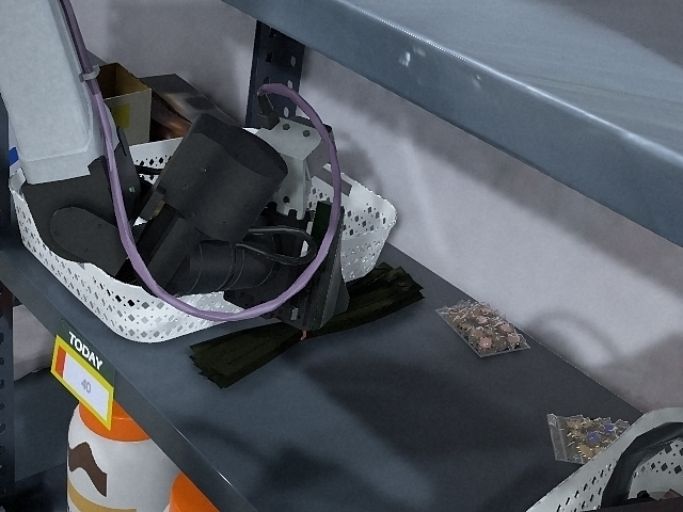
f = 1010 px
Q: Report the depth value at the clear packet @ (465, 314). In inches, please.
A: Looks like 38.4 in.
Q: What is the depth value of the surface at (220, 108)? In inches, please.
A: About 52.1 in.
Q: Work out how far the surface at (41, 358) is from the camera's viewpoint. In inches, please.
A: Somewhere near 56.0 in.
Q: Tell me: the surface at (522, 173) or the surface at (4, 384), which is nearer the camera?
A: The surface at (522, 173) sits closer.
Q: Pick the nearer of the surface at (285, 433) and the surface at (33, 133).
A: The surface at (33, 133) is nearer.
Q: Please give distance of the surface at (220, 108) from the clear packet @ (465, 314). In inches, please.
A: It comes to 20.2 in.
